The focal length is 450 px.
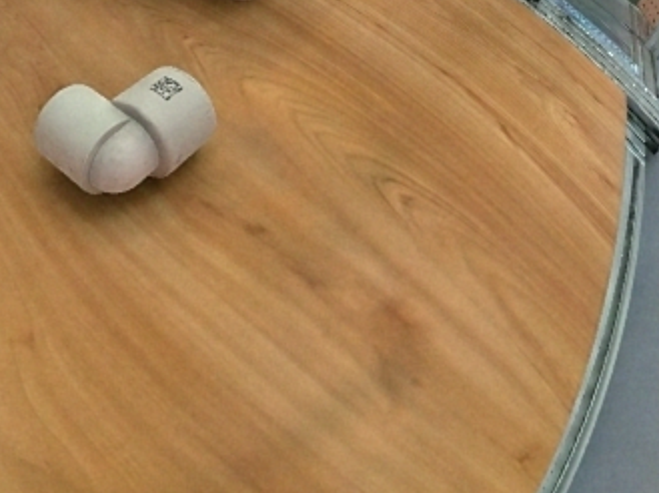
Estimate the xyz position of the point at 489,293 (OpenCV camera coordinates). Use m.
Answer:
(0.080, 0.024, 0.214)

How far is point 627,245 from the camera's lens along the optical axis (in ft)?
1.04

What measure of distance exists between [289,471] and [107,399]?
2.66 inches

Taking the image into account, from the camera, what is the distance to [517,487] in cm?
17.4

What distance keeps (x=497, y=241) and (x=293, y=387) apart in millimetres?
135

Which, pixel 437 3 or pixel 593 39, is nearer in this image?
pixel 437 3

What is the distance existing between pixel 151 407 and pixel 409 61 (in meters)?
0.26

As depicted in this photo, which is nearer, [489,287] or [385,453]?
[385,453]

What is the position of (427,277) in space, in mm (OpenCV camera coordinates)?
(45, 15, 204)

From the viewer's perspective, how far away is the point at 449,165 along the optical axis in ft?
0.80

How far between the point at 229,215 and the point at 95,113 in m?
0.07

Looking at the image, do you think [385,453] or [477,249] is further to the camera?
[477,249]

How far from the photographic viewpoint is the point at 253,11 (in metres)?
0.25

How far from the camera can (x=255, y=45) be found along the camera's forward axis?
0.776 feet

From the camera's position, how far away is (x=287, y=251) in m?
0.18

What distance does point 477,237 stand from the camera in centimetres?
22.7

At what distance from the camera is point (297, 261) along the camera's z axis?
184 mm
